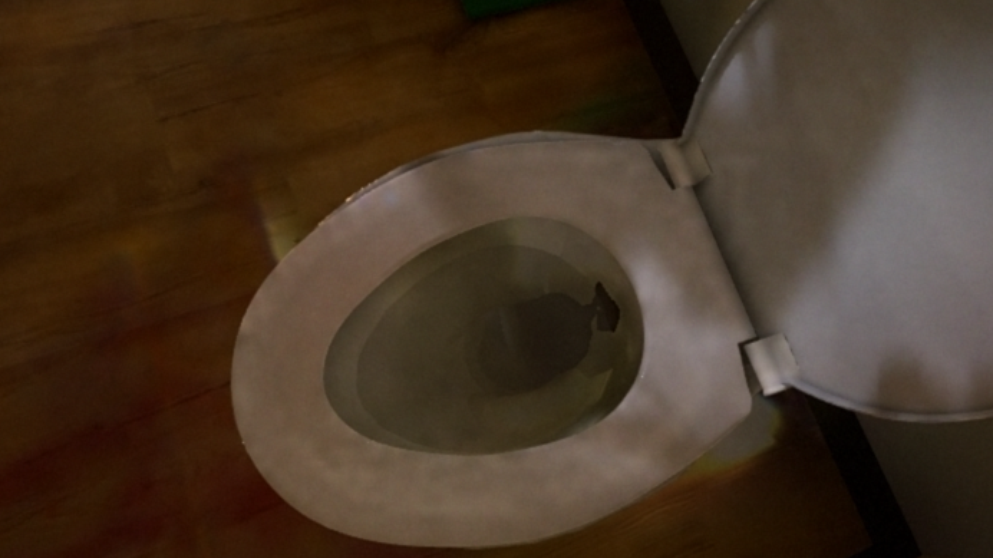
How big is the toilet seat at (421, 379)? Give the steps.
Physical span ≈ 44.3 cm
Endpoints: (249, 454), (719, 251)
Apparent span = √((719 − 249)² + (454 − 251)²) = 512 px
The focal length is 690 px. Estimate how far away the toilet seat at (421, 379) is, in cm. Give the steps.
Distance from the camera = focal length × physical span / apparent span = 690 × 44.3 / 512 = 59.7 cm
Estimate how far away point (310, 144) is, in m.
1.062
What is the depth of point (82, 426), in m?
0.892
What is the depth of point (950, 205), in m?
0.462
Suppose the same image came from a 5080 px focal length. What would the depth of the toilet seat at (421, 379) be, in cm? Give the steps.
Distance from the camera = focal length × physical span / apparent span = 5080 × 44.3 / 512 = 439.5 cm
